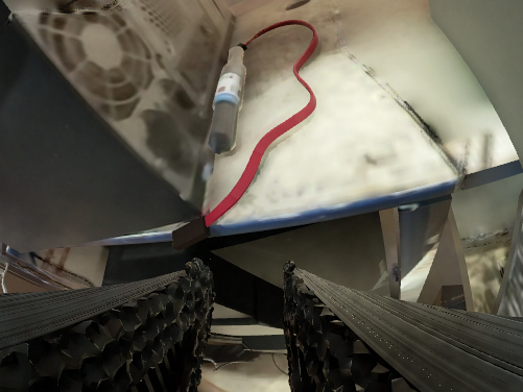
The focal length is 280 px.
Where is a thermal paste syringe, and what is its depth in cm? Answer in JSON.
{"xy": [221, 120], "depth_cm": 19.9}
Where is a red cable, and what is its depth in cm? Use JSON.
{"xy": [179, 237], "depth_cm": 17.2}
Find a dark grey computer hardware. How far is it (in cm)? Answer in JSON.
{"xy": [89, 148], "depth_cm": 13.0}
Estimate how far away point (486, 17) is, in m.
0.097
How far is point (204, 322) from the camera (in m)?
0.067
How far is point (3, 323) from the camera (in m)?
0.015
